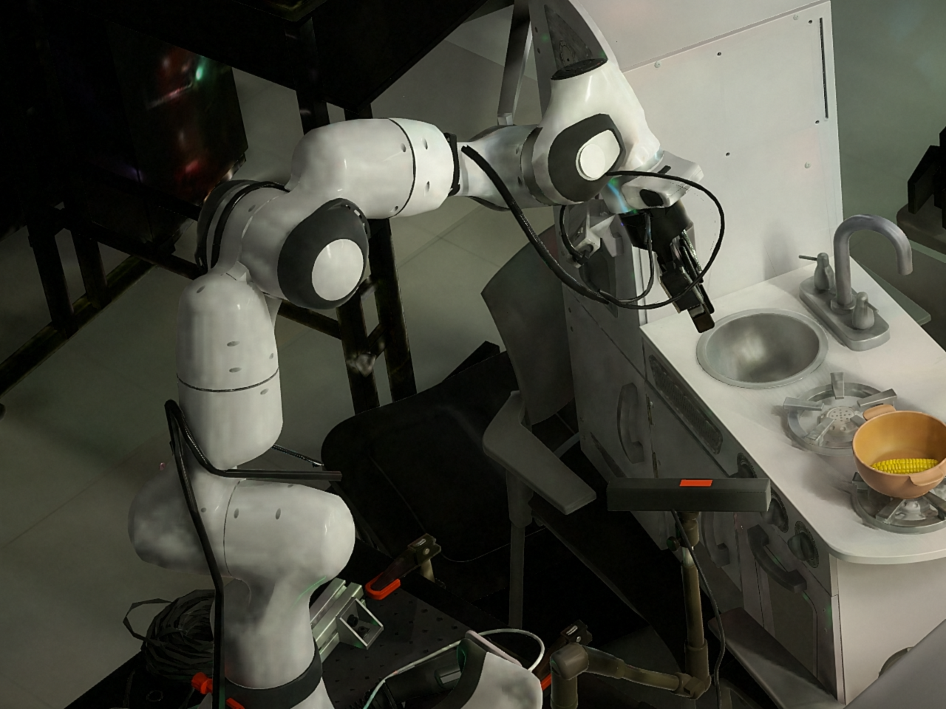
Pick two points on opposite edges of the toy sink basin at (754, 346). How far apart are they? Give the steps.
Physical span ~ 16.6 cm
Edges: (696, 348), (828, 348)
Span in pixels = 828 - 696 = 132 px
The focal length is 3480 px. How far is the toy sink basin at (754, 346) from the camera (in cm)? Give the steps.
Distance = focal length * physical span / span in pixels = 3480 * 16.6 / 132 = 437.6 cm
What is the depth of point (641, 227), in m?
4.05
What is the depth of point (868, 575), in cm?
413.5
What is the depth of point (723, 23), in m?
4.29
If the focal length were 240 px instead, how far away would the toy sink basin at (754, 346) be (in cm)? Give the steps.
Distance = focal length * physical span / span in pixels = 240 * 16.6 / 132 = 30.2 cm
